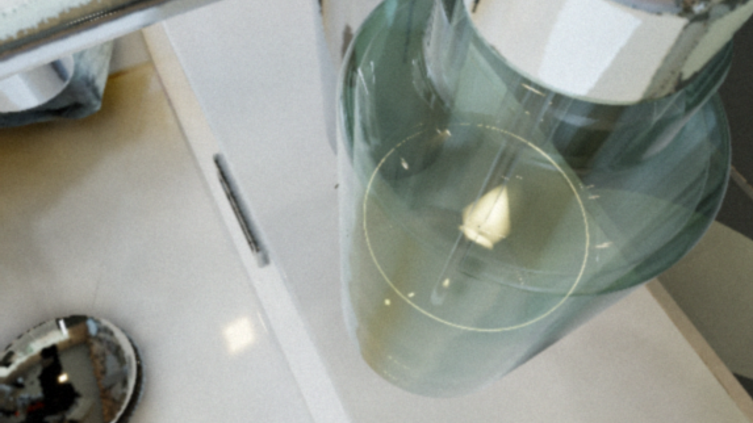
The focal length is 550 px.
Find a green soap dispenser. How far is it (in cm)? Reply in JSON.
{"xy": [582, 108], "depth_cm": 6.6}
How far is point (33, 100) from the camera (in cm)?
11.8
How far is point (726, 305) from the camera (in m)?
0.181
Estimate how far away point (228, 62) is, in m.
0.236
